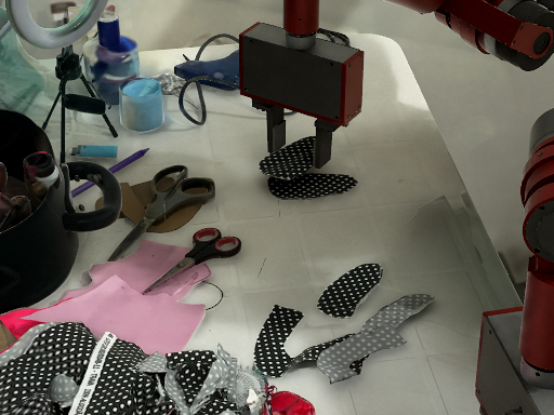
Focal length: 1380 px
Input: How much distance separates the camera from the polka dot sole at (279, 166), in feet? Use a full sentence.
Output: From the viewpoint of this photo, the polka dot sole at (279, 166) is 5.6 ft away.
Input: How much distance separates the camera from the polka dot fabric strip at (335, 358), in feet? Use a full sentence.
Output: From the viewpoint of this photo, the polka dot fabric strip at (335, 358) is 4.7 ft away.
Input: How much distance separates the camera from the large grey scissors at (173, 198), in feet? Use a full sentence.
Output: From the viewpoint of this photo, the large grey scissors at (173, 198) is 5.5 ft away.
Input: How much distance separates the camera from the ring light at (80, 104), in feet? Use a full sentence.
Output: From the viewpoint of this photo, the ring light at (80, 104) is 5.8 ft away.
